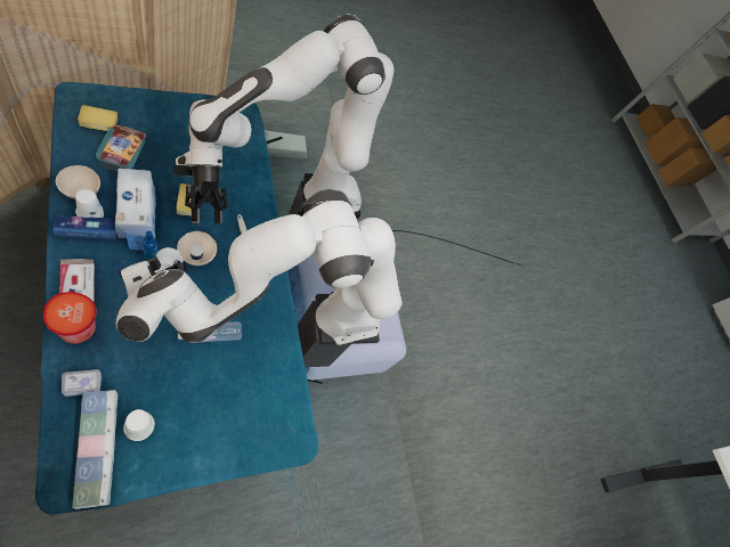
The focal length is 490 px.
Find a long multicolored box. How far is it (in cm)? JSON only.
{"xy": [103, 403], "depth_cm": 126.6}
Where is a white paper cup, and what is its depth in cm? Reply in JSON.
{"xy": [135, 431], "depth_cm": 123.0}
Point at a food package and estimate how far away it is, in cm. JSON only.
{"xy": [116, 146], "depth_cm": 156.1}
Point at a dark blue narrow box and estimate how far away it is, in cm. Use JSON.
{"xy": [97, 226], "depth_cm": 147.0}
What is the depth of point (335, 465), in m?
2.178
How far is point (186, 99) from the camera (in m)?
1.844
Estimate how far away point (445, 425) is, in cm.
244.4
